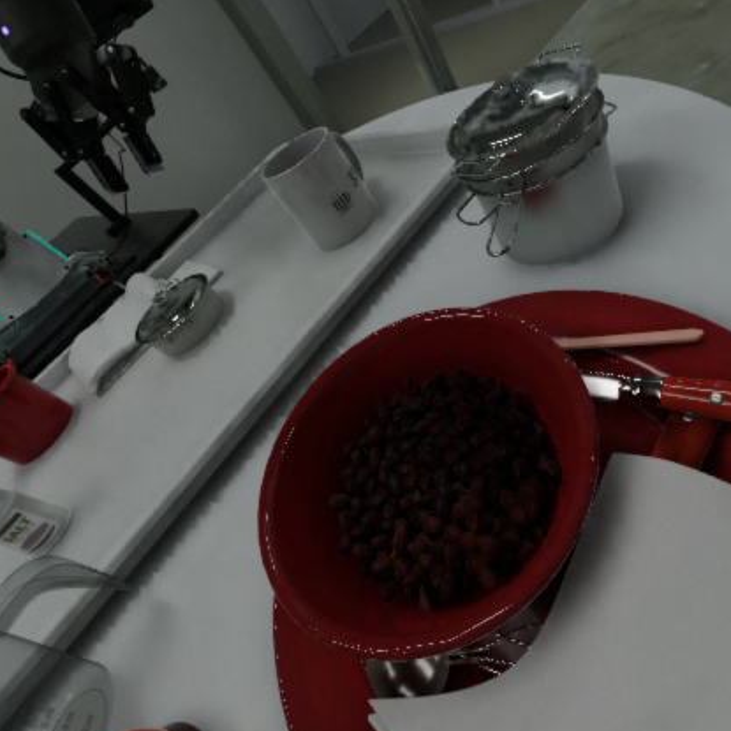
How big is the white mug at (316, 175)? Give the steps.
True span ≈ 12.4 cm
Edge pixels: (290, 142), (363, 234)
Apparent span = √((363 - 290)² + (234 - 142)²) = 117 px
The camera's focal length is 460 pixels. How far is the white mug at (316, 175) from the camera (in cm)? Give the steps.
Depth = focal length · true span / apparent span = 460 · 12.4 / 117 = 48.8 cm
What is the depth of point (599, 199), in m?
0.294
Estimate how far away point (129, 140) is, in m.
0.431
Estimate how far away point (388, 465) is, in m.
0.237
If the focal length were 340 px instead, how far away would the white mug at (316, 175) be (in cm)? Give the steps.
Depth = focal length · true span / apparent span = 340 · 12.4 / 117 = 36.0 cm
